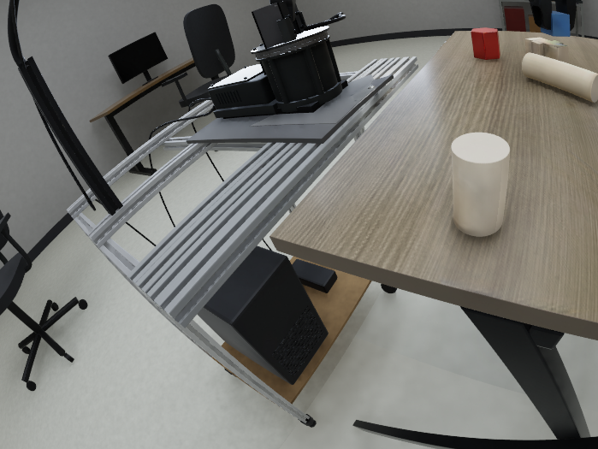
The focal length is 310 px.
Prompt: Is the blue cube @ x=559, y=28 less than 100 millimeters away from where the picture was taken?
Response: no

Prompt: How far would I have to move to get from the surface at x=156, y=138 to the red hexagonal block @ x=491, y=47 in a straight line?
Response: 612 millimeters

Prompt: camera distance: the surface at x=256, y=369 less than the red hexagonal block @ x=491, y=47?
Response: no

Prompt: How far back from the lens is the surface at x=75, y=159?
Response: 292 millimeters

Prompt: What's the depth of the surface at x=429, y=160 in this frame?
Response: 207 millimeters

Prompt: How far does the surface at x=488, y=34 lie from the point of view of this shot?
Response: 308 millimeters

Prompt: What's the distance to the upright cylinder @ x=475, y=162 from the camera position?
Response: 118 millimeters

Prompt: distance camera the surface at x=489, y=328
Response: 134 millimeters

